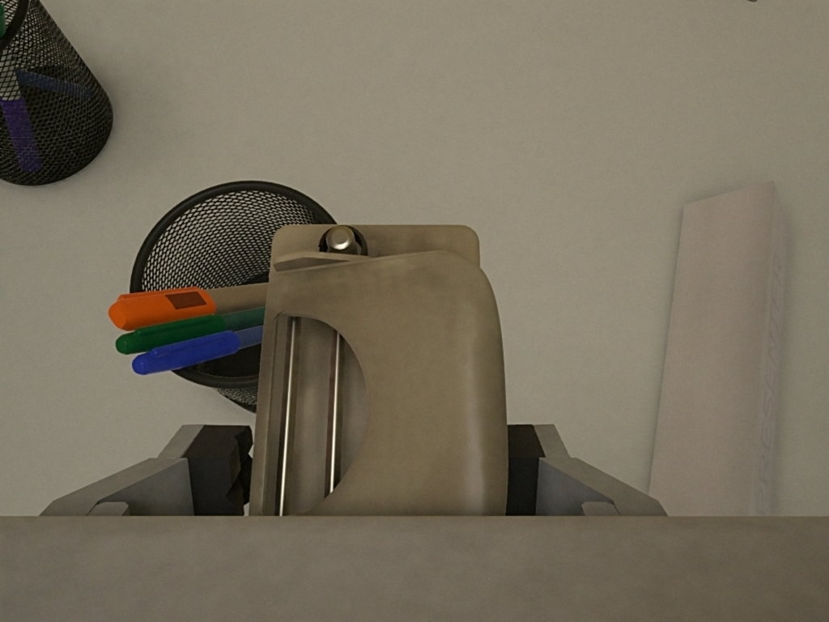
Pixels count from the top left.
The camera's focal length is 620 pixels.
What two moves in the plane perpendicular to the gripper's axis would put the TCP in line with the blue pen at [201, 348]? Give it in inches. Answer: Shift 2.9 in left and 0.4 in down.
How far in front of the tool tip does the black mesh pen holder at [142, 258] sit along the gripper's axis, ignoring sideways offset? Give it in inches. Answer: Around 4.7 in to go.
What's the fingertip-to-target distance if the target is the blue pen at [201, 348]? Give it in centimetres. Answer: The gap is 12.2 cm.
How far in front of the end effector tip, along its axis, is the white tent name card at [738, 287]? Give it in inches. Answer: 7.1 in ahead.
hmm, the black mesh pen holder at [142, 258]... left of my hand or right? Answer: Left, judging by the image.
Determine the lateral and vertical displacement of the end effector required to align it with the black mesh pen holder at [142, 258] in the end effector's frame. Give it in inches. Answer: Go 4.0 in left and 0.8 in up.
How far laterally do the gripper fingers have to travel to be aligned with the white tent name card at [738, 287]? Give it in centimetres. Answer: 17.7 cm right, roughly.
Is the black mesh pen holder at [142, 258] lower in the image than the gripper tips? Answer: No.
